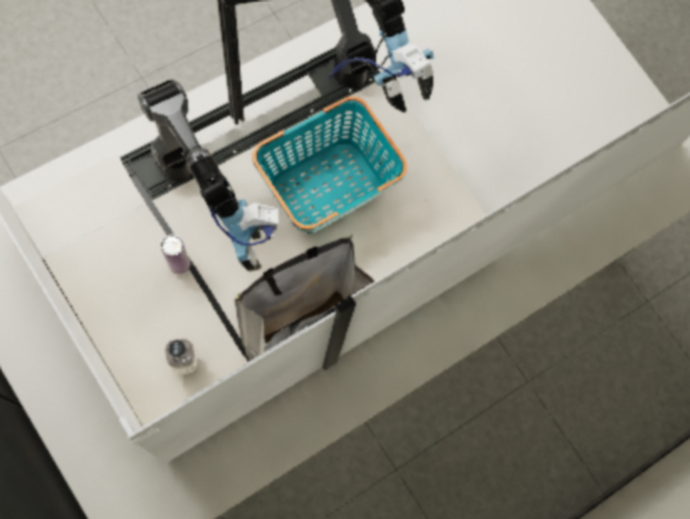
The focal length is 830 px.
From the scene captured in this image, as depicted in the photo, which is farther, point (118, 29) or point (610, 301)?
point (118, 29)

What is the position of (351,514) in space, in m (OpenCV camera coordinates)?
(0.023, 0.897, 2.868)

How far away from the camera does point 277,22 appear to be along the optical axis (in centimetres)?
348.2

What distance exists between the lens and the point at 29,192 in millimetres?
2373

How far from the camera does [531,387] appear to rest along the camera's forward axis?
306.7 cm

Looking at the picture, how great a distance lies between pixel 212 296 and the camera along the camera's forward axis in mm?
2200

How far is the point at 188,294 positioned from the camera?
219.7 cm

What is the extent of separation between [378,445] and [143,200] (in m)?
1.26

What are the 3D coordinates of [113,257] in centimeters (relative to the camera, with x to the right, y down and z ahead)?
(-60.4, -0.2, 221.4)

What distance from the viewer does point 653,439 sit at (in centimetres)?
303.7

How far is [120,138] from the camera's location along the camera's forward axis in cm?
244.7

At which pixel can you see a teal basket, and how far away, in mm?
(378,183), 2339 mm

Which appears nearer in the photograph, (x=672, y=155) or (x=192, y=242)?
(x=192, y=242)

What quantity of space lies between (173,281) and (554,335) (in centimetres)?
157.9

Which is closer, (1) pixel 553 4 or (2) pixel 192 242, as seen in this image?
(2) pixel 192 242

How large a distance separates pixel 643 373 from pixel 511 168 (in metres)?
1.13

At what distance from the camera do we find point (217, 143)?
8.090 feet

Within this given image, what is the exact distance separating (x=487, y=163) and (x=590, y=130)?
35.4 centimetres
